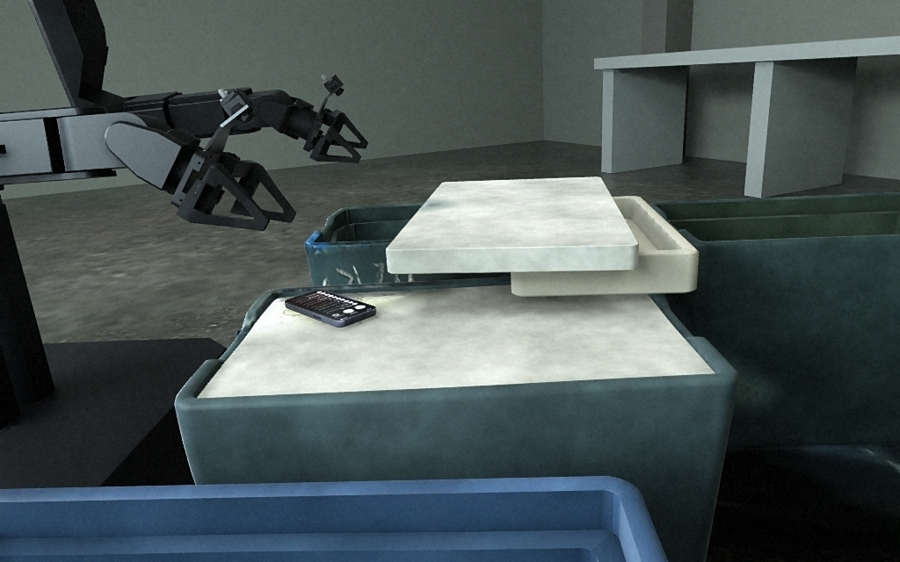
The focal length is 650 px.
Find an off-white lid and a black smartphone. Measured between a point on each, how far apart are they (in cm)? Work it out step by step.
Off-white lid: at (529, 228), depth: about 95.1 cm
Black smartphone: at (329, 304), depth: about 96.9 cm
Offset across the image: about 31.9 cm
Depth offset = 96.9 - 95.1 = 1.8 cm
Distance = sqrt(offset across the image^2 + depth offset^2) = sqrt(31.9^2 + 1.8^2) = 32.0 cm
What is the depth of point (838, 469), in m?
1.245
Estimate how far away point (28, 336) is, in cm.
113.6
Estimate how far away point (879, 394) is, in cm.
126.2
